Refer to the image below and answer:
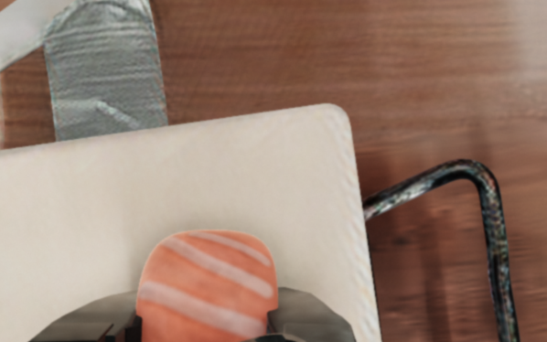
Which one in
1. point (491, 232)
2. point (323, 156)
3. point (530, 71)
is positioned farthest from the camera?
point (530, 71)

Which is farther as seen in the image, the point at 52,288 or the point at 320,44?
the point at 320,44

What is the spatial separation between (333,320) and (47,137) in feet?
0.64

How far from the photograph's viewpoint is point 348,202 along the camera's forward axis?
0.19 m

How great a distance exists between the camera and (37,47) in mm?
291

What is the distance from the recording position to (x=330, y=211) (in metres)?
0.19

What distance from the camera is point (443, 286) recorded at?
29.4 cm

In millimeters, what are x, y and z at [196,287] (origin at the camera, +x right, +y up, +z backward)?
(-17, -26, -148)

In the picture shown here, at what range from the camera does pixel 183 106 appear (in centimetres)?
29.2

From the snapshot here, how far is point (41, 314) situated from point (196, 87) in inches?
5.20

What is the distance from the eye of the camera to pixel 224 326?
0.14m

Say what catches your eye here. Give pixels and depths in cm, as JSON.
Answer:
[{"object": "drawer", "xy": [494, 214], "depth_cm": 24.9}]

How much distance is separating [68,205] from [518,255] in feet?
0.65

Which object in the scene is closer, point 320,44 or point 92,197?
point 92,197

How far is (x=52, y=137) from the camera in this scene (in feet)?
0.96

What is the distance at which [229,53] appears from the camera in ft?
0.95

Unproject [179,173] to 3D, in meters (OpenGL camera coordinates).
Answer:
(-0.026, -0.001, -0.187)

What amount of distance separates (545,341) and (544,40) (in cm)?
13.1
